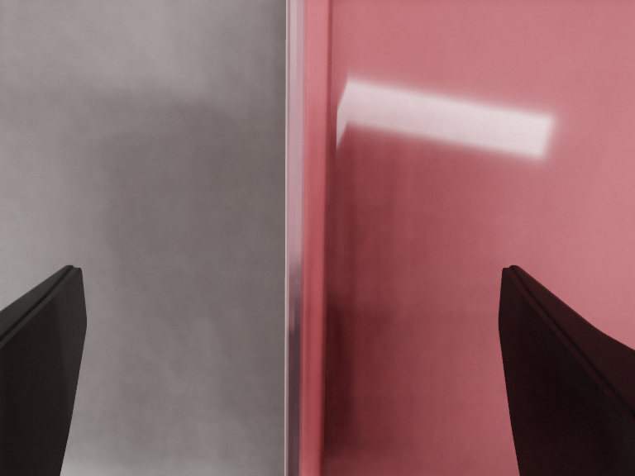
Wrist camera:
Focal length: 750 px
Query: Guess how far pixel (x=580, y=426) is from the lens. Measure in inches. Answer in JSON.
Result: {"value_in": 3.8}
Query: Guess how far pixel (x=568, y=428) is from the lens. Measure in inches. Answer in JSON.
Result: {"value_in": 4.0}
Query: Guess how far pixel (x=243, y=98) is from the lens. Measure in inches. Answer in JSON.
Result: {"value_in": 8.1}
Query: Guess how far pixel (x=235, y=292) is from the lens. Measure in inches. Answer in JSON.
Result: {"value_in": 8.7}
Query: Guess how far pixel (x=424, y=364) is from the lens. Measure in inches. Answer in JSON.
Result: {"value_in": 8.9}
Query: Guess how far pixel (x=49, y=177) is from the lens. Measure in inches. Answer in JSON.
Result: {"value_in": 8.3}
